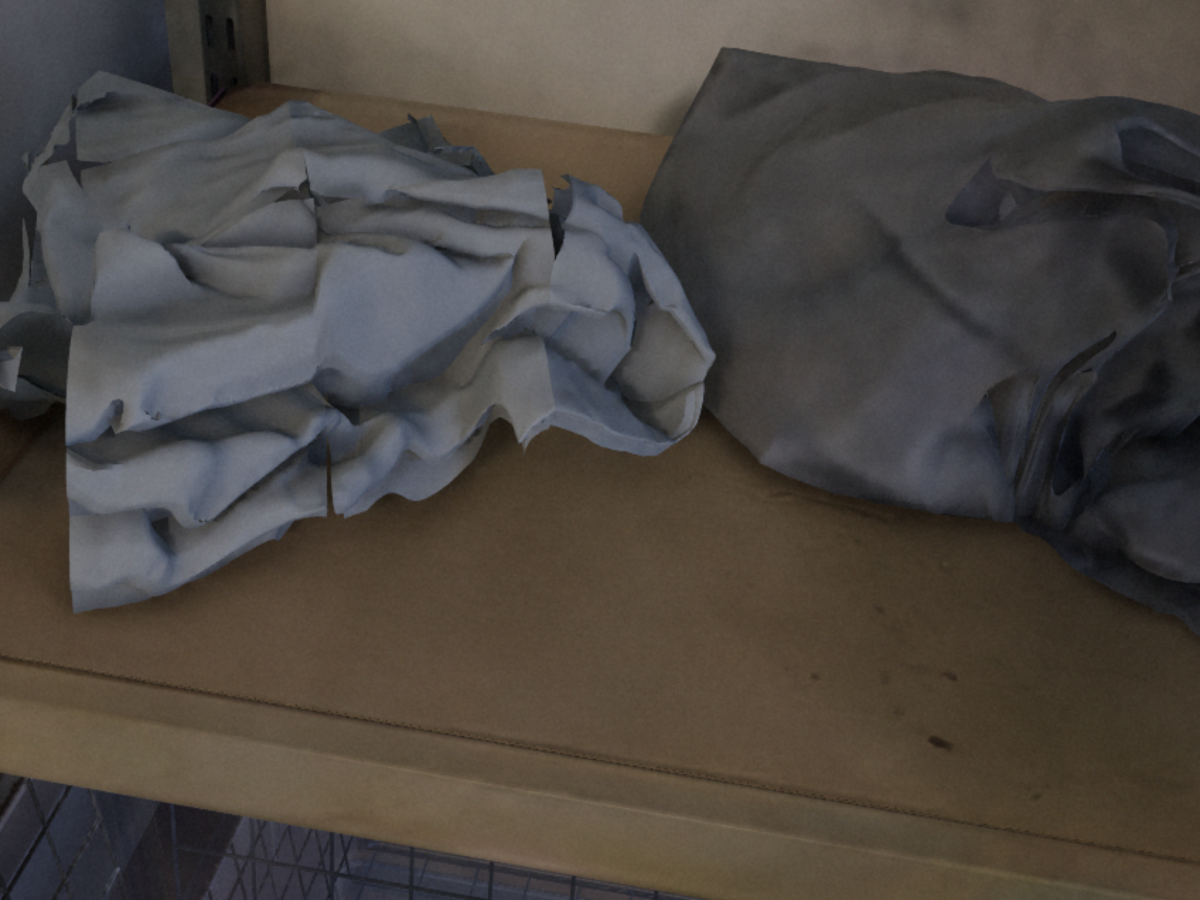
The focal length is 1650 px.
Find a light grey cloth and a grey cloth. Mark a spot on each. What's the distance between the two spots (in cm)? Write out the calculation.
Light grey cloth: pixel (412, 239), depth ~ 51.4 cm
Grey cloth: pixel (1117, 381), depth ~ 55.1 cm
Gap in the image plane ~ 23.4 cm
Depth gap = 55.1 - 51.4 = 3.7 cm
Straight-line distance = sqrt(gap in the image plane**2 + depth gap**2) = sqrt(23.4**2 + 3.7**2) = 23.7 cm
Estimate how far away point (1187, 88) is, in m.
0.802
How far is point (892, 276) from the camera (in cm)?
56.5
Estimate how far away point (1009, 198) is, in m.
0.547
